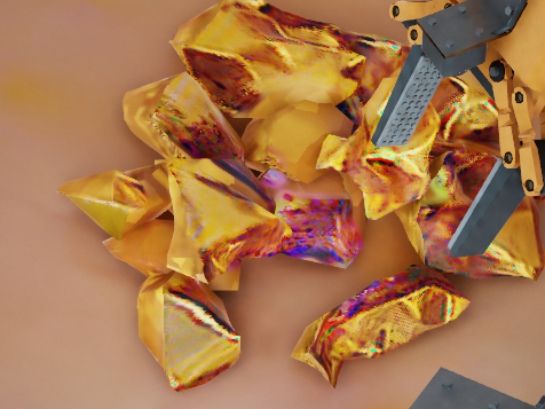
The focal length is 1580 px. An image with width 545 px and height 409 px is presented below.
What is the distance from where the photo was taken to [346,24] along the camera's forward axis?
1.08m

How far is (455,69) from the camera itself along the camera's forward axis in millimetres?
744

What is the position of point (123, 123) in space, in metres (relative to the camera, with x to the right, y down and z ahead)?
(-0.095, -0.052, 1.006)

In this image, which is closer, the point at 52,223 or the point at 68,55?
the point at 52,223

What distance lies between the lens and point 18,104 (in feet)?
3.33

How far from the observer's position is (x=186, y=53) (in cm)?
99.8

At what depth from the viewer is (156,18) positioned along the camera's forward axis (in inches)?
42.32

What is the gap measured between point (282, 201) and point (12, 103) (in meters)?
0.20

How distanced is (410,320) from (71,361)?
19.1cm

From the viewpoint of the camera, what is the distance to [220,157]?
95.1 cm

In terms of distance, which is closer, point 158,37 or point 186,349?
point 186,349

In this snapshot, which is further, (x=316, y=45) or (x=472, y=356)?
(x=316, y=45)

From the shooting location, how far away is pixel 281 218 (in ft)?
3.05

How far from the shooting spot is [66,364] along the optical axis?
2.878ft

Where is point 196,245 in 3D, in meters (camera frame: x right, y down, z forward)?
(-0.041, 0.022, 0.849)

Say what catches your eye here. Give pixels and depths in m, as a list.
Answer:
- crumpled gold foil (399, 307): 0.884 m

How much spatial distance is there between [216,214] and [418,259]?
0.14 m

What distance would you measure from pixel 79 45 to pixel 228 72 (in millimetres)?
122
